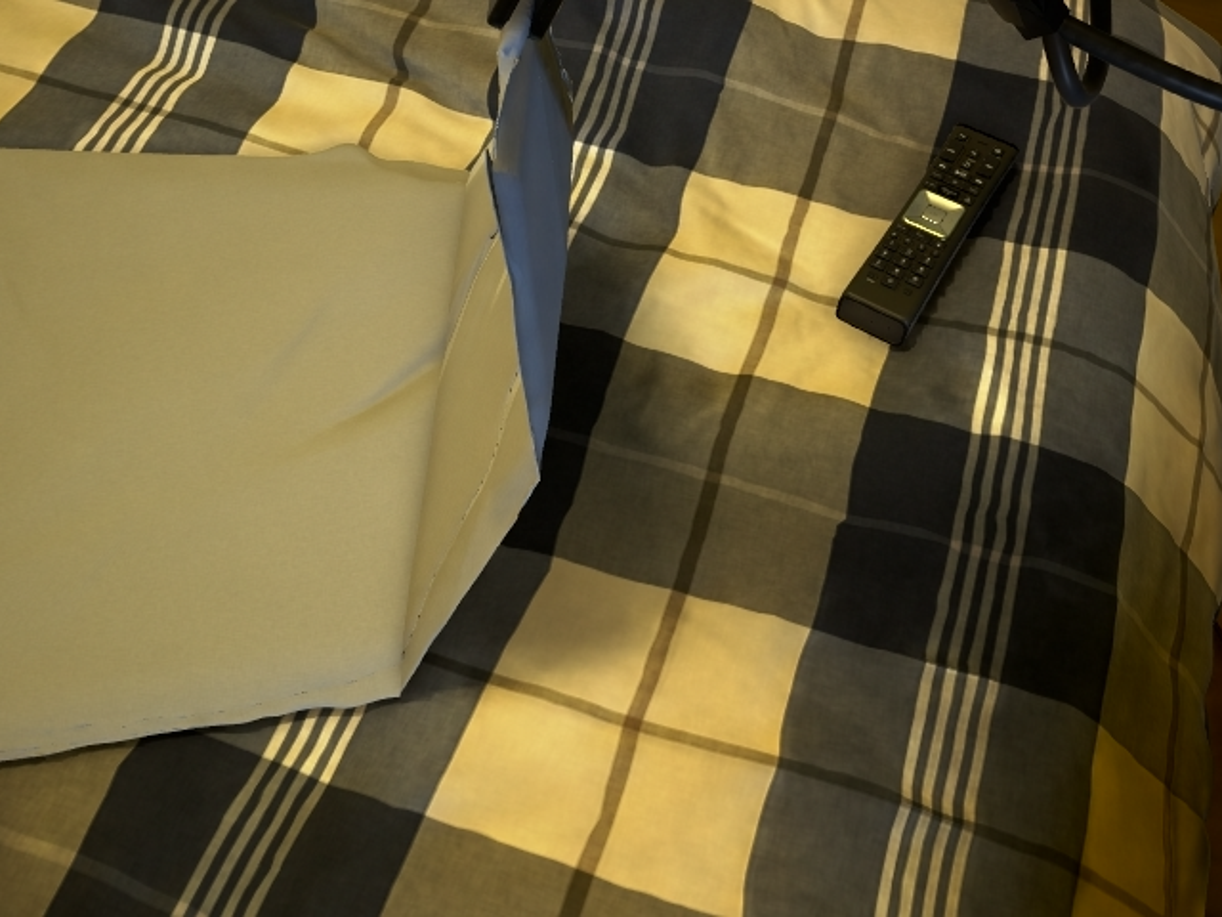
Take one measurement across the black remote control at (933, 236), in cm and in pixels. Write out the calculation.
Real size: about 4.5 cm
Edge pixels: (897, 214), (956, 250)
Size in the image = sqrt((956 - 897)^2 + (250 - 214)^2) = 69 px
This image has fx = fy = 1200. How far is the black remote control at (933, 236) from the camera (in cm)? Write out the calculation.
Depth = focal length * real size / size in the image = 1200 * 4.5 / 69 = 78.3 cm
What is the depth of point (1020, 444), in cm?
70.6
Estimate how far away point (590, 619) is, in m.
0.64
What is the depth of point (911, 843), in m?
0.58
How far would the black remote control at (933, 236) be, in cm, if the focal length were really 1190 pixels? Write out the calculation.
Depth = focal length * real size / size in the image = 1190 * 4.5 / 69 = 77.6 cm
